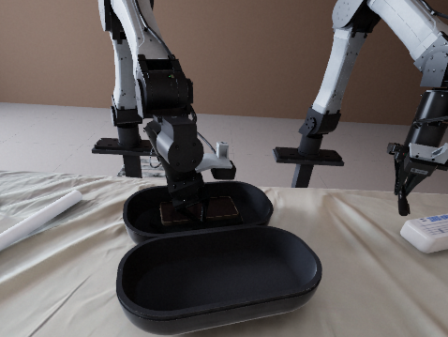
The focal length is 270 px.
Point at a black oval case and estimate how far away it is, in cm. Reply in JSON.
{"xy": [242, 256], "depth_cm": 48.7}
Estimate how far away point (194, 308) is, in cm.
32.2
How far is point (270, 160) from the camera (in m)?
2.10
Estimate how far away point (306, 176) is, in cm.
87.8
